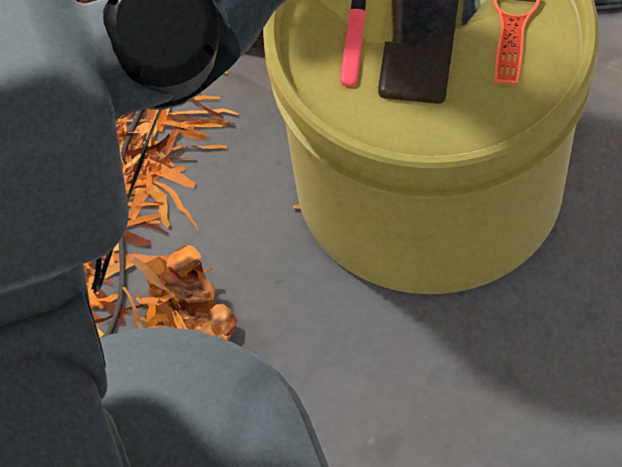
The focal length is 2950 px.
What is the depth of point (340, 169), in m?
3.07
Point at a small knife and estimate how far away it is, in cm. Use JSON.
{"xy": [351, 56], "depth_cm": 309.2}
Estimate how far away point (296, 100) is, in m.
3.04
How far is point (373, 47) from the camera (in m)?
3.11
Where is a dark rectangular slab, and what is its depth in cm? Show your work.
Pixel: (435, 13)
Opposite edges: (385, 39), (452, 48)
Size in pixels = sqrt((452 - 385)**2 + (48 - 39)**2) = 68 px
Actual size ~ 7.1 cm
Depth = focal length * actual size / size in pixels = 2950 * 7.1 / 68 = 308.0 cm
